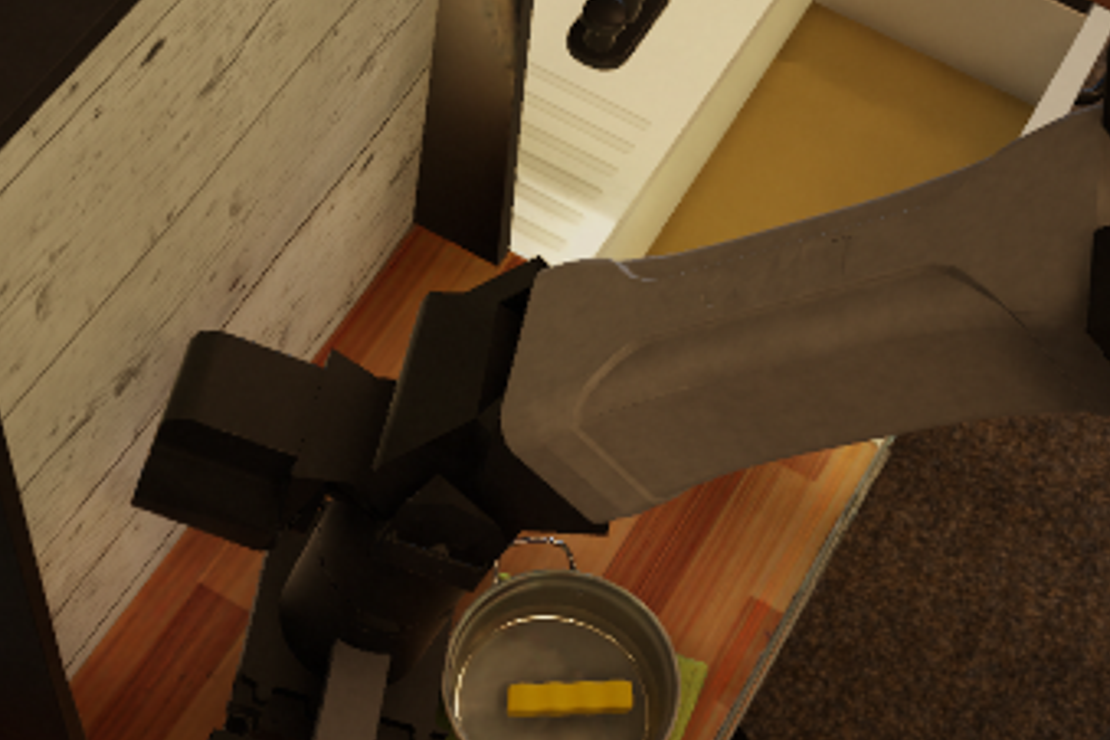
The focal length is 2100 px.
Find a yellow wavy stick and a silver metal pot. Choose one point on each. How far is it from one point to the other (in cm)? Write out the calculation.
Yellow wavy stick: at (532, 705), depth ≈ 86.2 cm
Silver metal pot: at (551, 623), depth ≈ 89.5 cm
Gap across the image ≈ 3.1 cm
Depth gap = 89.5 − 86.2 = 3.3 cm
Straight-line distance = √(gap across the image² + depth gap²) = √(3.1² + 3.3²) = 4.5 cm
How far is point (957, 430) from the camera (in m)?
1.60
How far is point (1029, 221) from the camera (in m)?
0.51
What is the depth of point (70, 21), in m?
0.60
